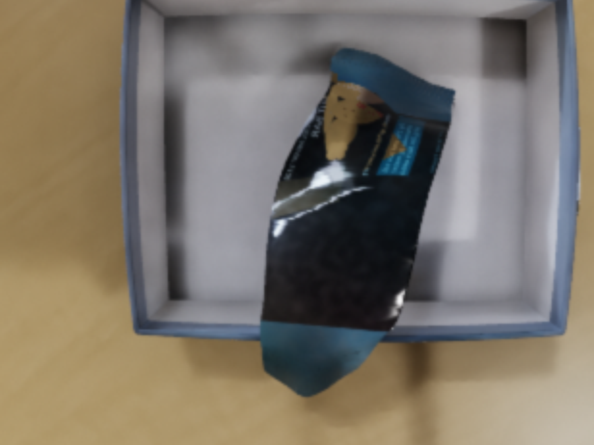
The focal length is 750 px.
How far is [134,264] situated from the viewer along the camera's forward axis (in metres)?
0.260

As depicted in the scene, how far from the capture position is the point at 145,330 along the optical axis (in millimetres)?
260

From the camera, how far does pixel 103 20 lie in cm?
30.5

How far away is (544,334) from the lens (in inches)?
10.04

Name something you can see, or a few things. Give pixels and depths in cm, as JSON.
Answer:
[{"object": "wrapped snack bar", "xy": [338, 182], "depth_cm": 25.6}]

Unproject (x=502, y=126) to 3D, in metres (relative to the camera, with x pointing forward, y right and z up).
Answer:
(0.302, 0.085, 0.041)

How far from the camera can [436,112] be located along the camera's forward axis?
0.279 metres

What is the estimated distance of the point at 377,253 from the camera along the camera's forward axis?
242mm

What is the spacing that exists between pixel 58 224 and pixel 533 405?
225 mm

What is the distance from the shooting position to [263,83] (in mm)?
304

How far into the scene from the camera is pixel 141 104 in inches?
10.75

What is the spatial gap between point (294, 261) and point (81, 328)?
0.397 feet

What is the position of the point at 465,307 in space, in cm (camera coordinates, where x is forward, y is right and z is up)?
(29.9, 6.9, -3.4)
